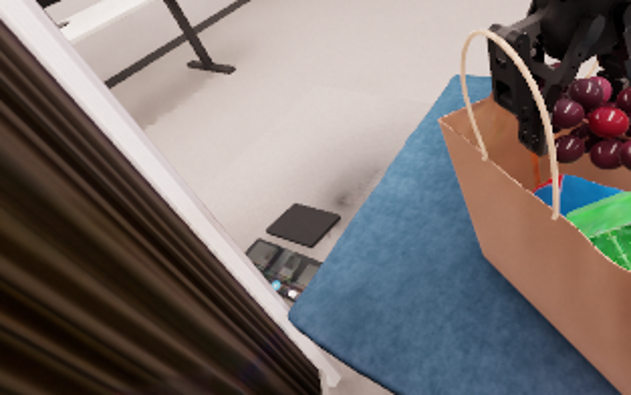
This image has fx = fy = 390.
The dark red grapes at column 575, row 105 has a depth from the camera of 9.0 inches.
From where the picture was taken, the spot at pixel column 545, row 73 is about 8.7 inches away.
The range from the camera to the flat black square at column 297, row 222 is 66.3 inches.
